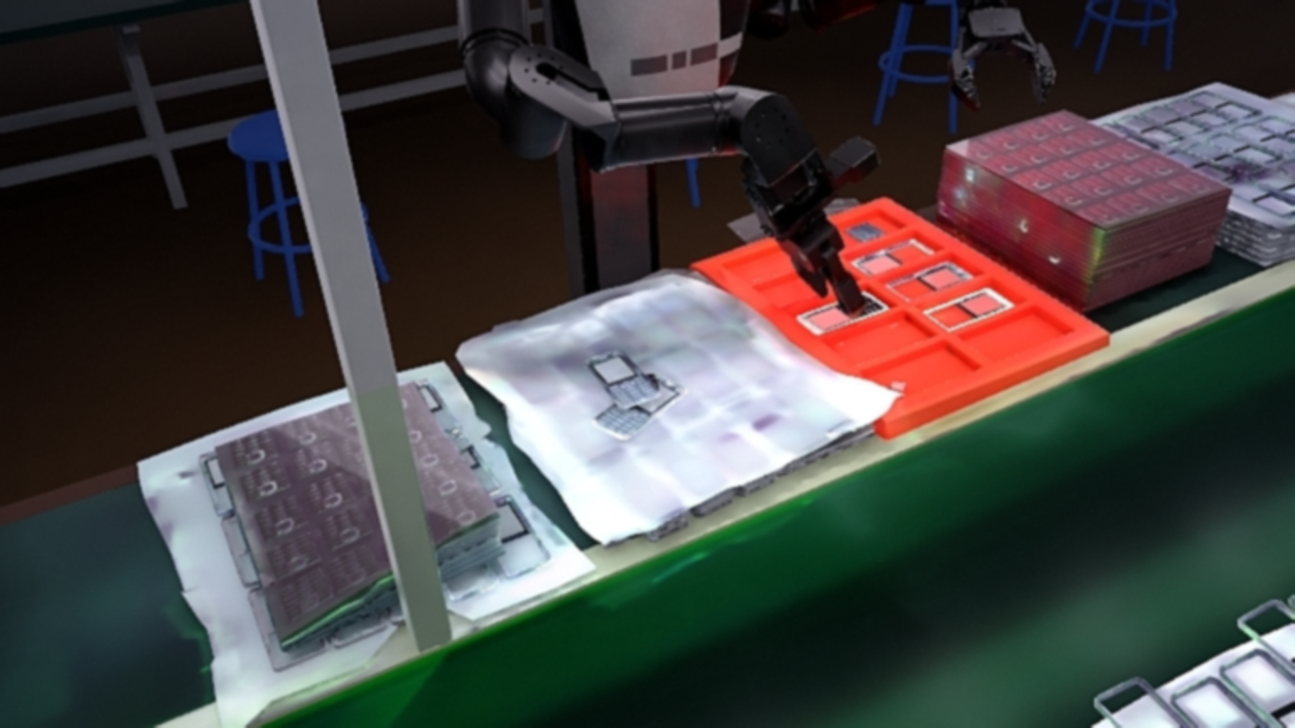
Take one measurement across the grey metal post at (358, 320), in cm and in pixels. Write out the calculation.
Real size ≈ 4.3 cm
Endpoints: (332, 327), (384, 314)
Size in pixels = √((384 - 332)² + (327 - 314)²) = 54 px
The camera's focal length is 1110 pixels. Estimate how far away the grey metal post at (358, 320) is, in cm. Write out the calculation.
Depth = focal length × real size / size in pixels = 1110 × 4.3 / 54 = 88.4 cm
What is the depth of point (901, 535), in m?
1.250
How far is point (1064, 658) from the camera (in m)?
1.103
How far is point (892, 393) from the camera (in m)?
1.356
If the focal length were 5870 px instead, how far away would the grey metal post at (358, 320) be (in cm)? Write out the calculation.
Depth = focal length × real size / size in pixels = 5870 × 4.3 / 54 = 467.4 cm
